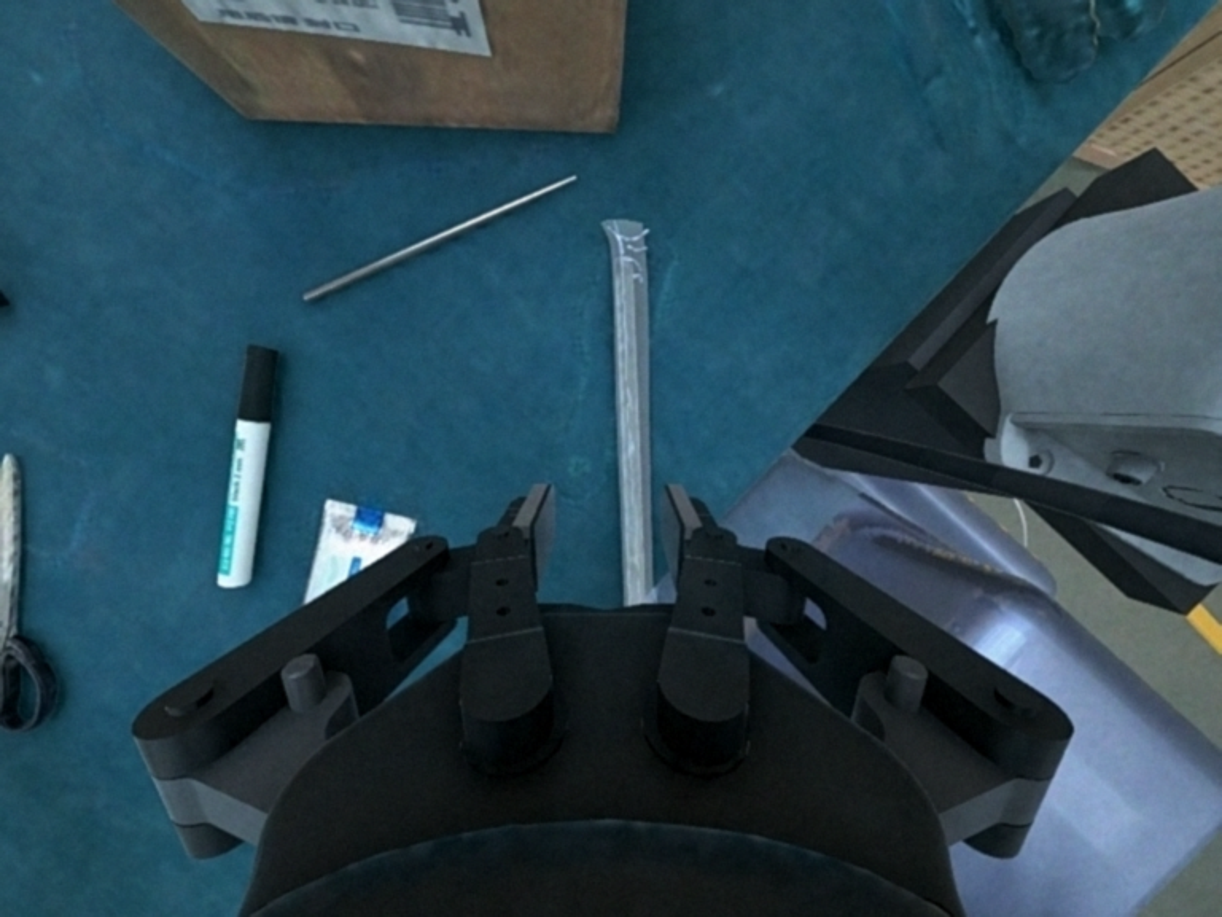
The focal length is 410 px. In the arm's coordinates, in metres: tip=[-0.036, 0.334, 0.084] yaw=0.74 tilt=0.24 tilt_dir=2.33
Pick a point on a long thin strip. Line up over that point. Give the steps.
Long thin strip: at (635, 263)
Spot straight below the gripper: (608, 480)
Gap right in the picture ≈ 0.015 m
Gap up in the picture ≈ 0.129 m
Picture right, in the arm's axes = (cos(yaw), sin(yaw)) = (cos(0.74), sin(0.74)) = (0.738, 0.674)
Picture up, in the arm's axes = (-sin(yaw), cos(yaw)) = (-0.674, 0.738)
Move = gap right · picture right + gap up · picture up = 0.015 · (0.738, 0.674) + 0.129 · (-0.674, 0.738) = (-0.076, 0.105) m
Goal = tip + move = (-0.036, 0.334) + (-0.076, 0.105) = (-0.112, 0.439) m
Length of the move = √((-0.076)² + 0.105²) = 0.130 m
Lined up to begin with (within 0.02 m)? 0.130 ≥ 0.02, so no
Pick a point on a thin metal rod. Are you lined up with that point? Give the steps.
Thin metal rod: at (355, 274)
Spot straight below the gripper: (608, 480)
Gap right in the picture ≈ -0.153 m
Gap up in the picture ≈ 0.125 m
Picture right, in the arm's axes = (cos(yaw), sin(yaw)) = (cos(0.74), sin(0.74)) = (0.738, 0.674)
Picture up, in the arm's axes = (-sin(yaw), cos(yaw)) = (-0.674, 0.738)
Move = gap right · picture right + gap up · picture up = -0.153 · (0.738, 0.674) + 0.125 · (-0.674, 0.738) = (-0.197, -0.011) m
Goal = tip + move = (-0.036, 0.334) + (-0.197, -0.011) = (-0.233, 0.323) m
Length of the move = √((-0.197)² + (-0.011)²) = 0.197 m
Lined up (within 0.02 m)? 0.197 ≥ 0.02, so no
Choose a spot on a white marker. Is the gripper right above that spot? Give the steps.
White marker: at (239, 562)
Spot straight below the gripper: (608, 480)
Gap right in the picture ≈ -0.224 m
Gap up in the picture ≈ -0.050 m
Picture right, in the arm's axes = (cos(yaw), sin(yaw)) = (cos(0.74), sin(0.74)) = (0.738, 0.674)
Picture up, in the arm's axes = (-sin(yaw), cos(yaw)) = (-0.674, 0.738)
Move = gap right · picture right + gap up · picture up = -0.224 · (0.738, 0.674) + (-0.050) · (-0.674, 0.738) = (-0.132, -0.188) m
Goal = tip + move = (-0.036, 0.334) + (-0.132, -0.188) = (-0.168, 0.146) m
Length of the move = √((-0.132)² + (-0.188)²) = 0.230 m
Lined up (within 0.02 m)? 0.230 ≥ 0.02, so no
